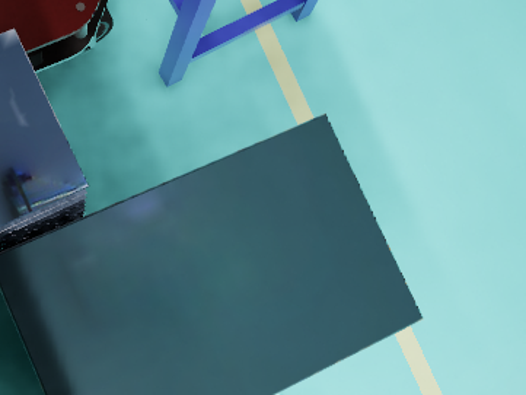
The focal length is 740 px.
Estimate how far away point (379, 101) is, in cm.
139.8
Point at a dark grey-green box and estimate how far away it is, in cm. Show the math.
Position in the image: (232, 249)
Opposite edges: (33, 367), (377, 220)
Size in pixels = sqrt((377 - 33)^2 + (367 - 220)^2) = 374 px
Actual size: about 45.3 cm
Distance = focal length * actual size / size in pixels = 740 * 45.3 / 374 = 89.6 cm
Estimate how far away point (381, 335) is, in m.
0.910
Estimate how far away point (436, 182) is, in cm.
138.8
